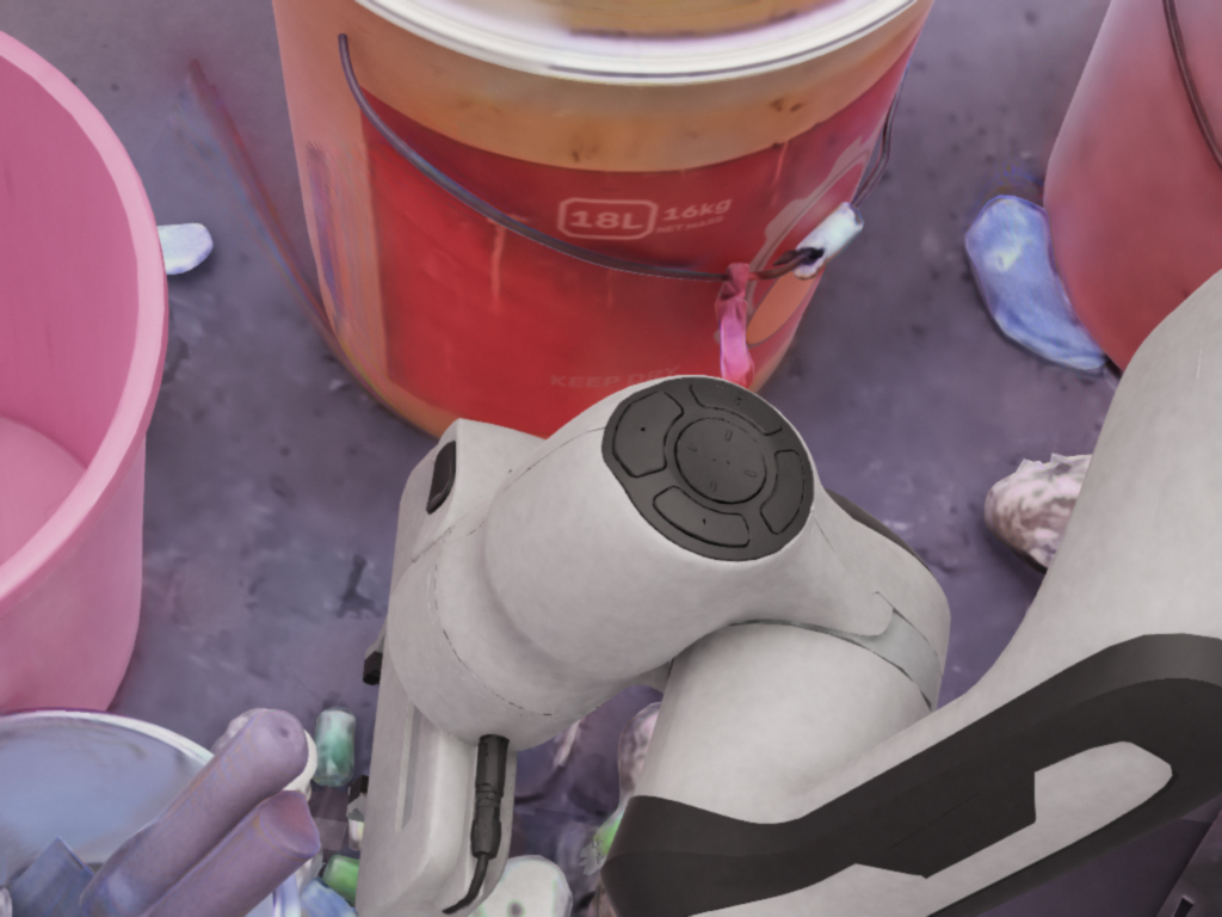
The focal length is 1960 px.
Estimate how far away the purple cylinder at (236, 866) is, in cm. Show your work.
Actual size: about 2.5 cm
Edge pixels: (218, 848), (266, 897)
Size in pixels = sqrt((266 - 218)^2 + (897 - 848)^2) = 69 px
Depth = focal length * actual size / size in pixels = 1960 * 2.5 / 69 = 71.0 cm
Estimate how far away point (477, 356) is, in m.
0.883
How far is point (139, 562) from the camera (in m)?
0.851
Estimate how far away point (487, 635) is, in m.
0.695
